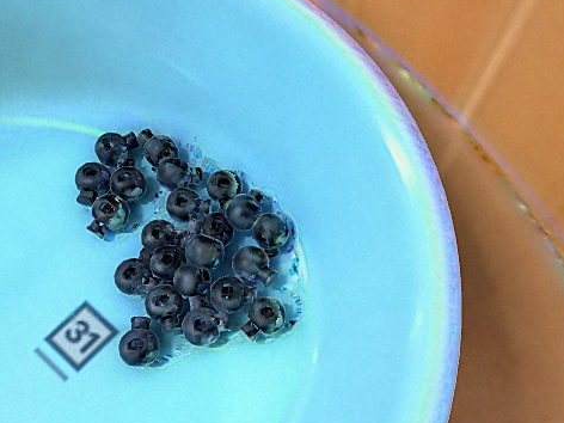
The camera sees the small dark ball seen at (267, 323) at a depth of 25.3 centimetres.
Of the spot at pixel (420, 329) and the spot at pixel (20, 276), the camera is closer to the spot at pixel (420, 329).
The spot at pixel (6, 235) lies at roughly 28.4 centimetres from the camera.
In this image, the depth of the spot at pixel (277, 136) is roughly 26.6 centimetres.
The small dark ball seen at (267, 323) and the spot at pixel (420, 329) sit about 9.0 centimetres from each other.
The camera is separated from the spot at pixel (416, 265) by 19.3 centimetres.
The distance from the camera to the spot at pixel (381, 255) is 21.4 centimetres.
The spot at pixel (237, 118) is at a depth of 27.9 centimetres.
